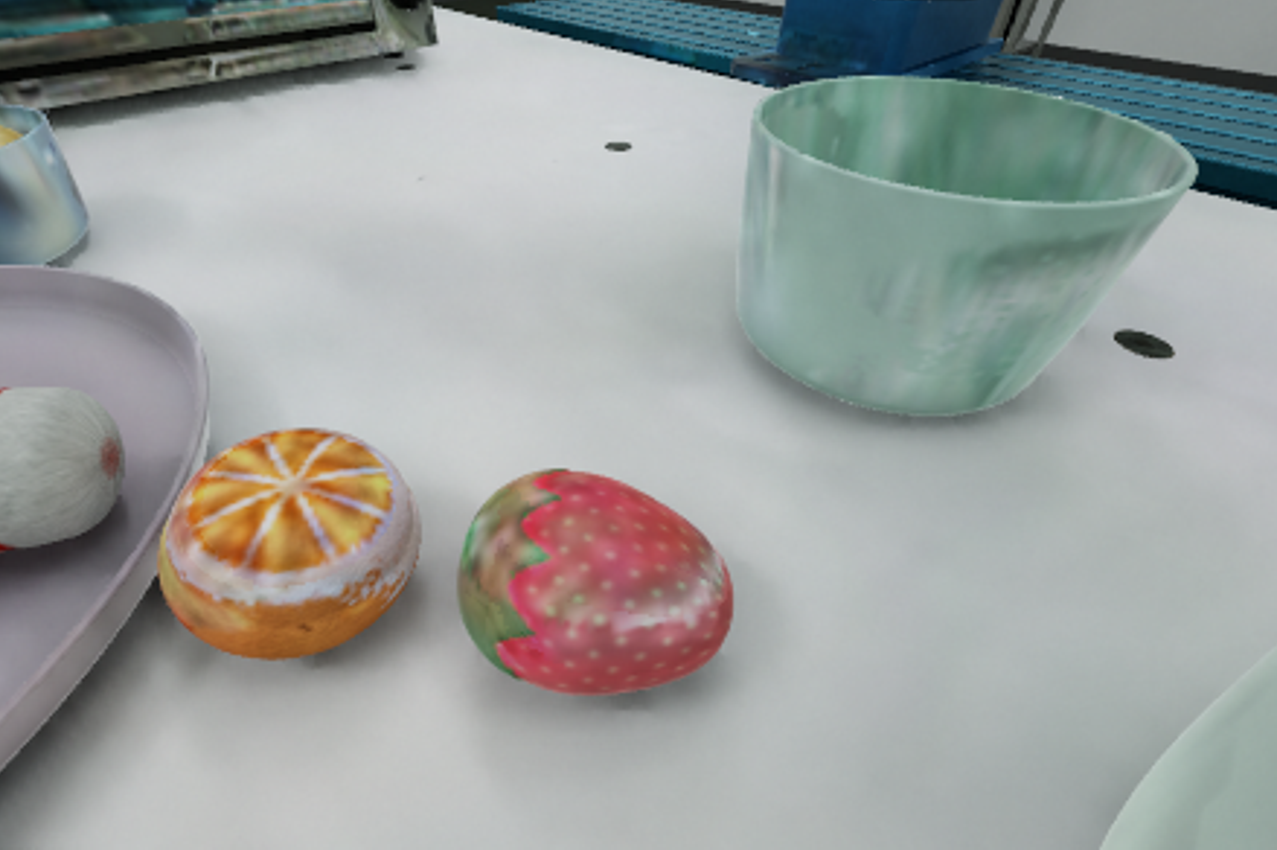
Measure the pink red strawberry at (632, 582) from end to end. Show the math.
True size: about 5.8 cm
Opposite edges: (457, 582), (732, 582)
Apparent size = 732 - 457 = 275 px
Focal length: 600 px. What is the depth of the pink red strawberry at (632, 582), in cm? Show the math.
Distance from the camera = focal length * true size / apparent size = 600 * 5.8 / 275 = 12.7 cm
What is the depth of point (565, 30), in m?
0.79
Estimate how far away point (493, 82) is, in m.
0.55
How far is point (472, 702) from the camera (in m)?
0.14
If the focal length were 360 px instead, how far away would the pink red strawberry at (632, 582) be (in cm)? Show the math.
Distance from the camera = focal length * true size / apparent size = 360 * 5.8 / 275 = 7.6 cm
